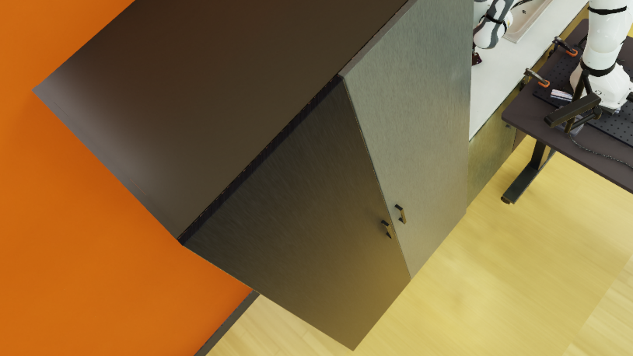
Is it more than 4 feet from the camera to the point at (x=470, y=214)? Return JSON.
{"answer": true}

how much further back is the point at (x=497, y=329) compared to the point at (x=278, y=238)
Report lengths in feet. Return JSON.
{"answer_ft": 4.0}

Tell me how far it is between the point at (x=51, y=218) and the point at (x=278, y=238). Report lengths in feet. Return JSON.
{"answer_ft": 2.5}

